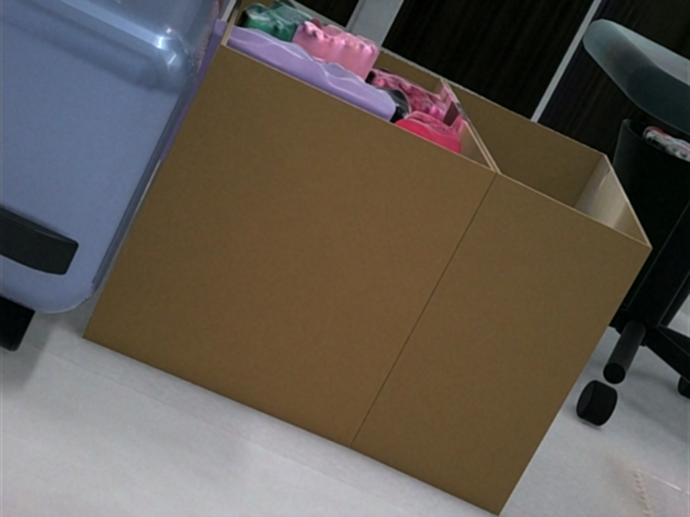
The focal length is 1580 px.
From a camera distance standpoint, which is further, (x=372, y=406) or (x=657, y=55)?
(x=657, y=55)

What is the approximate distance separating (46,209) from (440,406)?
498 mm

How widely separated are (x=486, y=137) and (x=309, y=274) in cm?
47.6

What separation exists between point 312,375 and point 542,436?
9.73 inches

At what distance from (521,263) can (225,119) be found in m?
0.33

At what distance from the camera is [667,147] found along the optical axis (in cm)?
263.2

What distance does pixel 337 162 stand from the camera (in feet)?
5.06

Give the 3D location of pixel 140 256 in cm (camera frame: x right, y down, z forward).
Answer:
(-20.2, -0.2, 156.1)

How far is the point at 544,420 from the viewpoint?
1636mm

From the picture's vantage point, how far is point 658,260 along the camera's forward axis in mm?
2259

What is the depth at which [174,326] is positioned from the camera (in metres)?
1.59

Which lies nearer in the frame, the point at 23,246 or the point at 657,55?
the point at 23,246

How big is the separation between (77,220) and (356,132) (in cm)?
31.9

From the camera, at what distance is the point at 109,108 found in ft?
4.30

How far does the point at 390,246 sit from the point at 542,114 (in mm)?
1296

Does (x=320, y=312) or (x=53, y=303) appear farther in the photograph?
(x=320, y=312)

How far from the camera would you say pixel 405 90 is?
72.14 inches

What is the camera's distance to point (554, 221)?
157.3 cm

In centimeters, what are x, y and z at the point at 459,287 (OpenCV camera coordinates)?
(11.5, 3.0, 159.5)

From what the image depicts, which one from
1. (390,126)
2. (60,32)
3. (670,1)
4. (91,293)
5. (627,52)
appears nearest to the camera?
(60,32)

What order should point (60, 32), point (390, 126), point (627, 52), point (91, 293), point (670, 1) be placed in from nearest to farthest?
point (60, 32)
point (91, 293)
point (390, 126)
point (627, 52)
point (670, 1)

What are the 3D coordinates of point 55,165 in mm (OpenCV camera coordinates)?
(-243, -78, 1327)

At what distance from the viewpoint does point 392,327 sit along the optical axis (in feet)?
5.27
